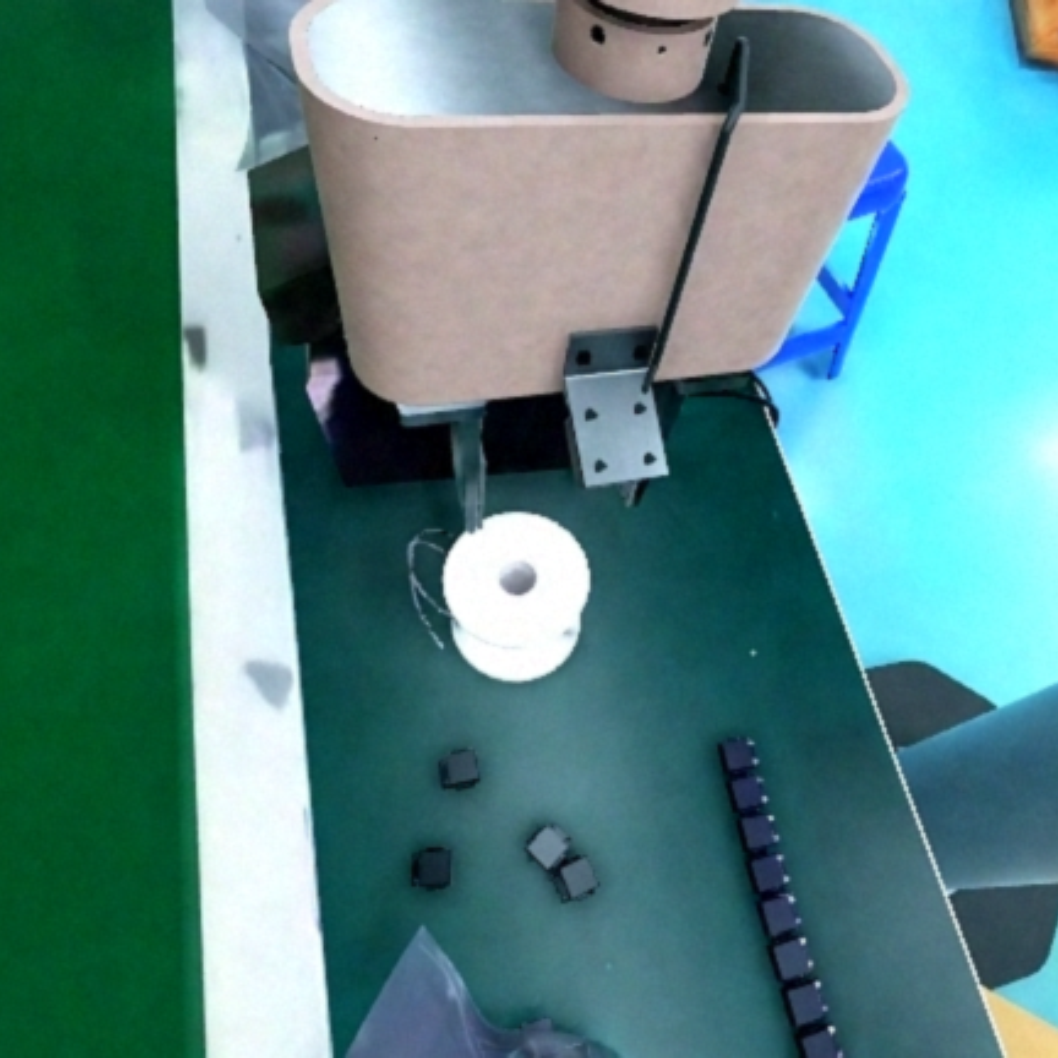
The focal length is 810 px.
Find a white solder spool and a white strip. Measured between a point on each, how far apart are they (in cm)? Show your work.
White solder spool: pixel (522, 601), depth ≈ 38.3 cm
White strip: pixel (241, 672), depth ≈ 40.7 cm
Gap across the image ≈ 15.0 cm
Depth gap = 40.7 - 38.3 = 2.4 cm
Distance = sqrt(gap across the image^2 + depth gap^2) = sqrt(15.0^2 + 2.4^2) = 15.2 cm
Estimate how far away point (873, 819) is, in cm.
42.1
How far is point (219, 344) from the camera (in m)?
0.489
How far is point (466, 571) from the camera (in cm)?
38.6
